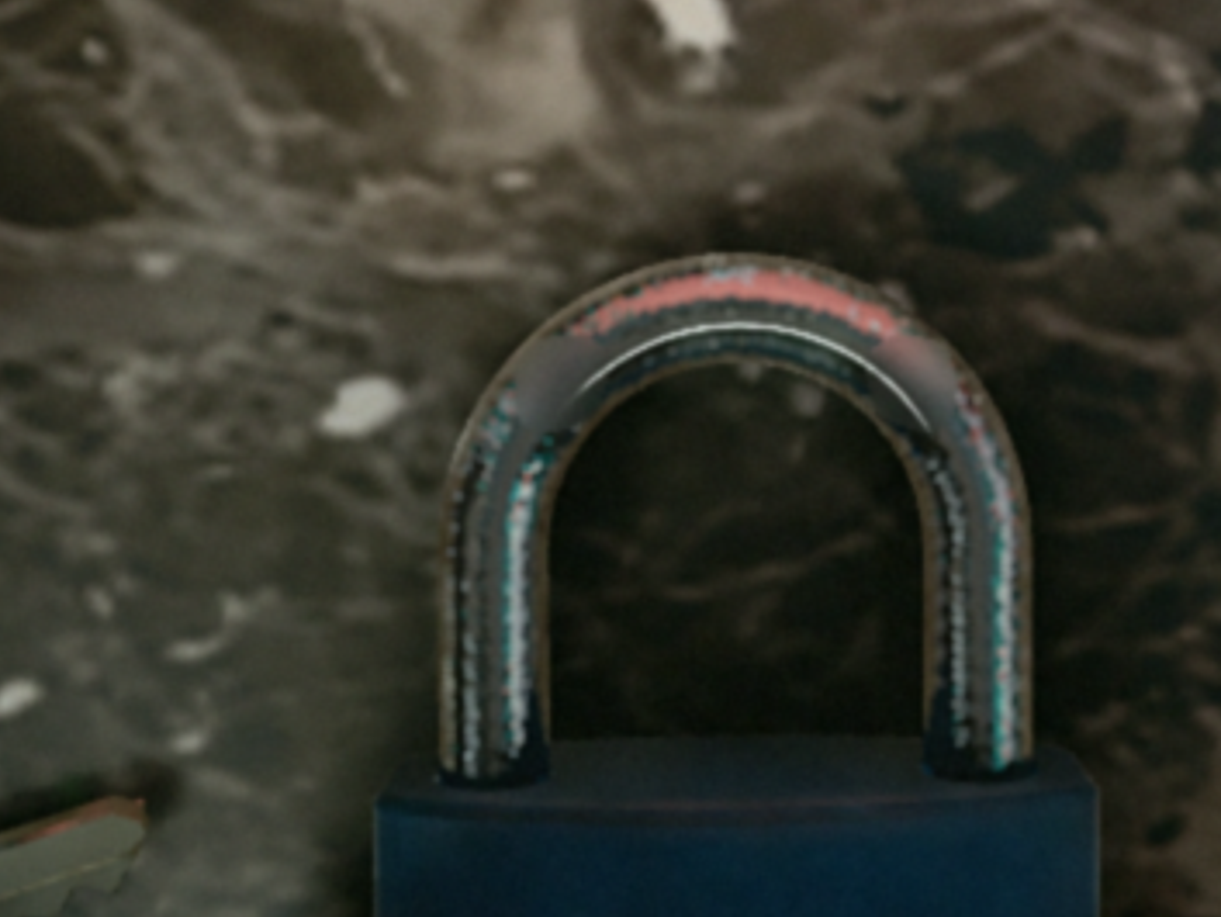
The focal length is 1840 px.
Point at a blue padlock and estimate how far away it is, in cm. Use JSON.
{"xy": [665, 904], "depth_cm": 9.0}
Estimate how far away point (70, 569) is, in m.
0.104
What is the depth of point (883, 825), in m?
0.091
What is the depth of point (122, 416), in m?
0.103
